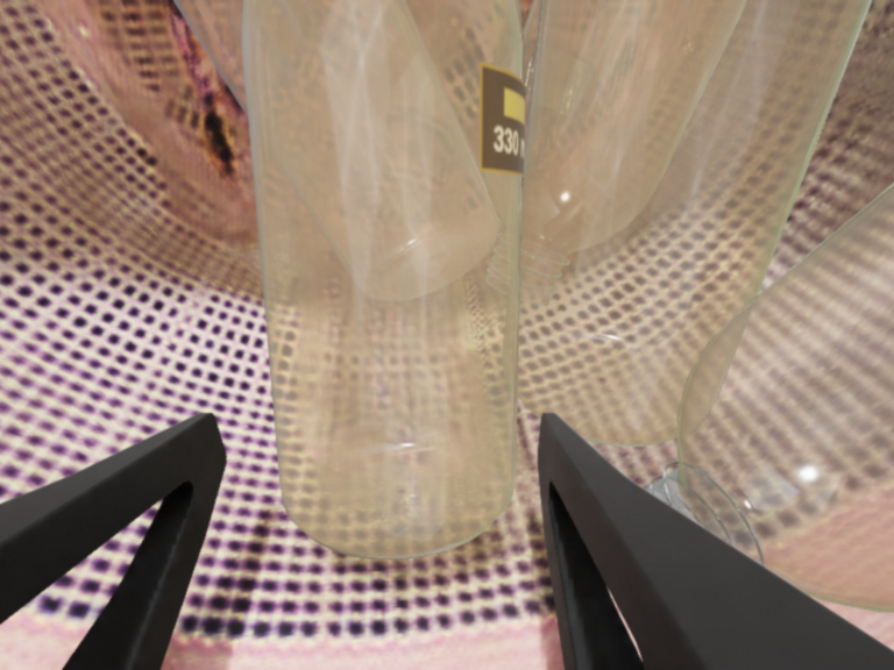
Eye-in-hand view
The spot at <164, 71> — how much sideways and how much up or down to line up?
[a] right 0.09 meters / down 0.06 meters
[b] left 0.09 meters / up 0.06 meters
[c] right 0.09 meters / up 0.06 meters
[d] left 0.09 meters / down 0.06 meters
[b]

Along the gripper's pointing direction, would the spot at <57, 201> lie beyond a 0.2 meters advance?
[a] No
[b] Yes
[a]

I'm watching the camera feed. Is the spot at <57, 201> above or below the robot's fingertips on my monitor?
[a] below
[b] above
[b]

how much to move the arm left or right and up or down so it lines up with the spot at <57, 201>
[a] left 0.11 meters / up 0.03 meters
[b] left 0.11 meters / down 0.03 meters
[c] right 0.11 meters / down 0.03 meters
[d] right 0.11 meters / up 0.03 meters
[a]

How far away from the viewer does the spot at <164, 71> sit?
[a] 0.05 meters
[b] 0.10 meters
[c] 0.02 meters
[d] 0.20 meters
[d]

